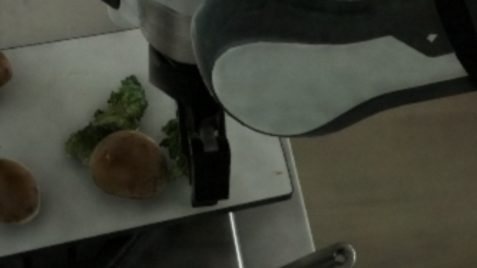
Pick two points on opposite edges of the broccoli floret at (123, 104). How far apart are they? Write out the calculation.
Physical size ≈ 3.5 cm
Endpoints: (110, 94), (140, 119)
Size in the image = √((140 - 110)² + (119 - 94)²) = 39 px
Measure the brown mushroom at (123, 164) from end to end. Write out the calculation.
Physical size ≈ 6.2 cm
Endpoints: (90, 164), (167, 164)
Size in the image = 167 - 90 = 77 px
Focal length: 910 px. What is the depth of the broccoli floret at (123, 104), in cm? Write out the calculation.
Distance from the camera = focal length · physical size / size in the image = 910 · 3.5 / 39 = 81.7 cm
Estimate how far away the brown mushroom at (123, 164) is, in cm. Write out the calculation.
Distance from the camera = focal length · physical size / size in the image = 910 · 6.2 / 77 = 73.3 cm
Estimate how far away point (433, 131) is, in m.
2.12
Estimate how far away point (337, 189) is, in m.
2.00
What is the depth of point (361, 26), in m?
0.44
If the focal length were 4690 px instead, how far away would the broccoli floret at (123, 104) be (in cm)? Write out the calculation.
Distance from the camera = focal length · physical size / size in the image = 4690 · 3.5 / 39 = 420.9 cm
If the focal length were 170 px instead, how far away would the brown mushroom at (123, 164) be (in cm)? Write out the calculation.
Distance from the camera = focal length · physical size / size in the image = 170 · 6.2 / 77 = 13.7 cm
